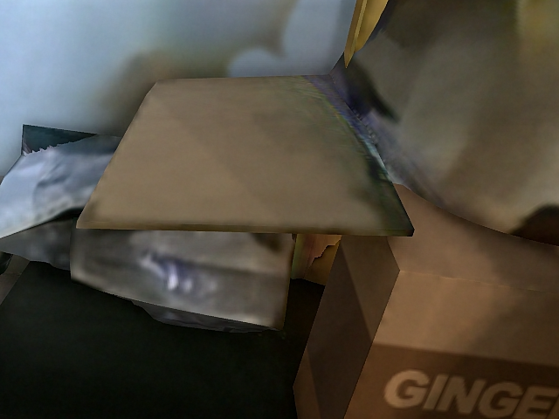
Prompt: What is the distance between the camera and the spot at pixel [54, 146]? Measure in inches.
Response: 12.2

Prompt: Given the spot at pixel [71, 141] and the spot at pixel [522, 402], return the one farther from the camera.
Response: spot at pixel [71, 141]

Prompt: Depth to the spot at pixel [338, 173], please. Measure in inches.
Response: 8.2

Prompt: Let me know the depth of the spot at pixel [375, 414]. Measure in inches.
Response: 7.9

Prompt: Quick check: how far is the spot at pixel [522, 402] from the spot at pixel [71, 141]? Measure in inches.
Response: 8.1

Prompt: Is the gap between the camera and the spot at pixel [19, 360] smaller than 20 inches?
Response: Yes.

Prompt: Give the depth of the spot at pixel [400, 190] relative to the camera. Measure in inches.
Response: 8.6

